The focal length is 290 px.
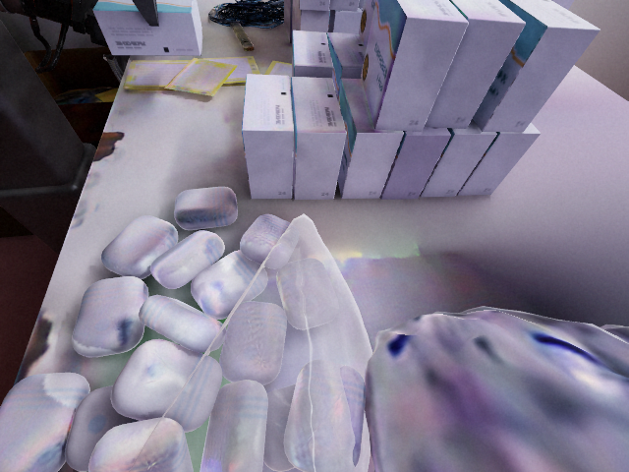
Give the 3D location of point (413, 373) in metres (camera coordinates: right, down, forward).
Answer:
(0.058, 0.081, 0.171)

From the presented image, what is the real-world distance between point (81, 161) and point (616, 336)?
2.196 feet

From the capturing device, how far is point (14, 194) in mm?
425

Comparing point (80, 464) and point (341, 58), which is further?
point (341, 58)

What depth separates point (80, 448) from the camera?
17.1 cm

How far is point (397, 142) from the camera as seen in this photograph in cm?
28.0

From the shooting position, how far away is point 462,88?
0.823 ft

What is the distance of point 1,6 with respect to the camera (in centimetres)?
42.2

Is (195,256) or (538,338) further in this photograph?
(195,256)

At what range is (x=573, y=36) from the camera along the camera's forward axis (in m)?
0.22

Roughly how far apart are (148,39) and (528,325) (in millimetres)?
471

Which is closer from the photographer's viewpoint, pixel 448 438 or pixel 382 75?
pixel 448 438

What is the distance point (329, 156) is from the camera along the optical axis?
0.937 feet

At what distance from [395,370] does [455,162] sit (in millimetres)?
230

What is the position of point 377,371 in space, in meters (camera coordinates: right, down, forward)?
(0.040, 0.086, 0.186)

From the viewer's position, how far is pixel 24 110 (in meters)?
0.36

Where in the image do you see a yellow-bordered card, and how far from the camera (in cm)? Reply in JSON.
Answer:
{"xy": [135, 71], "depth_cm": 45.5}

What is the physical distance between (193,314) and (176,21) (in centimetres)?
33.7
